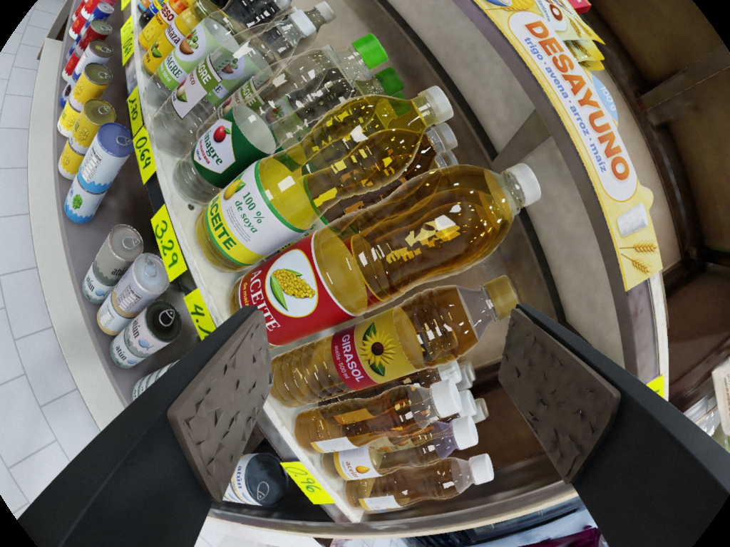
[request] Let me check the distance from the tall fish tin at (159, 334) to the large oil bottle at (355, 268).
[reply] 29.7 cm
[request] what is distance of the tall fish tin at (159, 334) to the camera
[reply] 31.3 cm
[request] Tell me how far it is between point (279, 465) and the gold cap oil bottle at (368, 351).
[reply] 32.0 cm
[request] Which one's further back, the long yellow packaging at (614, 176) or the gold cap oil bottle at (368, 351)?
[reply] the gold cap oil bottle
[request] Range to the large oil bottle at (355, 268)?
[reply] 20.0 cm
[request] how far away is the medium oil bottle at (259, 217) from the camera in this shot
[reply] 21.6 cm
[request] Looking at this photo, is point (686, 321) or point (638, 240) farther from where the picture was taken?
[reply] point (686, 321)
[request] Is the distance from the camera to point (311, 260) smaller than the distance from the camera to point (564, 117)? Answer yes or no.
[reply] no
